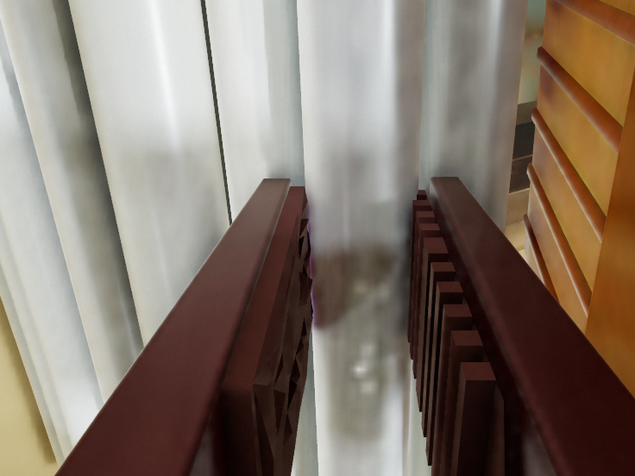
What's the z-distance of the surface at <78, 56> from the camera?
A) 502mm B) 137mm C) 262mm D) 71mm
D) 71mm
What's the z-distance of the surface at <451, 388> from the camera?
A) 41mm B) 21mm C) 80mm
A) 41mm
What's the z-distance of the surface at <478, 237> from the camera?
A) 98mm B) 54mm
B) 54mm
